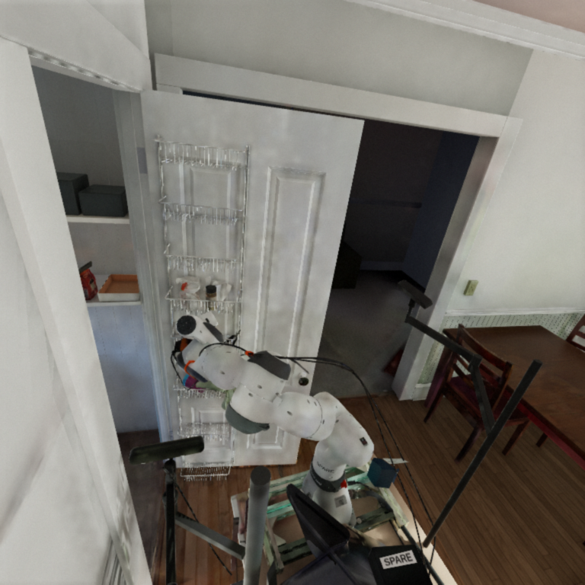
Q1. Tell me if the shallow open box at pixel (124, 284) is beyond 0.7 m from the camera.
A1. yep

Q2. what depth is the spot at pixel (417, 52) at
A2. 1.48 m

Q3. depth of the chair at pixel (465, 399) relative to the spot at pixel (291, 362), how much more
A3. 0.56 m

